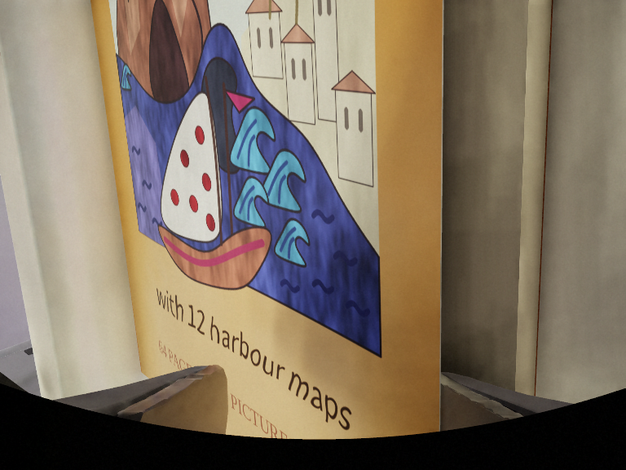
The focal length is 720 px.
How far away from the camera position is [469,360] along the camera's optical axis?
0.127m

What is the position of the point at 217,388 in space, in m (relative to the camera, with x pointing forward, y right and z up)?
(0.119, -0.016, -0.025)

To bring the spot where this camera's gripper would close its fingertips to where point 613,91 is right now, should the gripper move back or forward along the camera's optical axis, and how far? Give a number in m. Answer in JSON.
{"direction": "back", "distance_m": 0.023}

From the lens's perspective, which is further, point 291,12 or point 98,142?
point 98,142

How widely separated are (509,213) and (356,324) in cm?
3.1

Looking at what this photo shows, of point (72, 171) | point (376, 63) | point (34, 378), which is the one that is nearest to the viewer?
point (376, 63)

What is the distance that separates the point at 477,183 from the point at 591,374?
0.037 meters

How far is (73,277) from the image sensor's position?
199mm

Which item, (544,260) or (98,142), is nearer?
(544,260)

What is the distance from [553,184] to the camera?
0.115m

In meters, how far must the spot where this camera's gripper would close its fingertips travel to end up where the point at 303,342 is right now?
0.011

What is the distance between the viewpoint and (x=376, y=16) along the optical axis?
102mm

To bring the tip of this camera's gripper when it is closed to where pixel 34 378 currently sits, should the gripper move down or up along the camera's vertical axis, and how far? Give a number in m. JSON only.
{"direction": "down", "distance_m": 0.035}

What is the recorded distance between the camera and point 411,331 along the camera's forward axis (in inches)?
4.34

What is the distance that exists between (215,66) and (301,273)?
0.045 m

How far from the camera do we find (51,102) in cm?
18.6

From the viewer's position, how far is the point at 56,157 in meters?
0.189

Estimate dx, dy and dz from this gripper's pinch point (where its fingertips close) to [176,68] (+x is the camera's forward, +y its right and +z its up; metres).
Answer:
(0.028, -0.031, 0.059)

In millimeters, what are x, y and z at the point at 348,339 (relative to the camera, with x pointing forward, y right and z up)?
(125, 6, -18)

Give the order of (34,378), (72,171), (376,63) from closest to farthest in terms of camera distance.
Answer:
(376,63)
(72,171)
(34,378)

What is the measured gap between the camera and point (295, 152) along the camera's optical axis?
127 millimetres

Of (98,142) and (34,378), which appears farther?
(34,378)

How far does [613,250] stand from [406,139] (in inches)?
1.48

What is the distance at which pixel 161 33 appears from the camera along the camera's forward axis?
157mm

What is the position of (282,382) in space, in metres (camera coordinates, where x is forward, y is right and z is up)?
(0.149, -0.006, -0.030)

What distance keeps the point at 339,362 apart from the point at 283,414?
29 mm

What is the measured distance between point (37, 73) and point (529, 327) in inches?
5.29
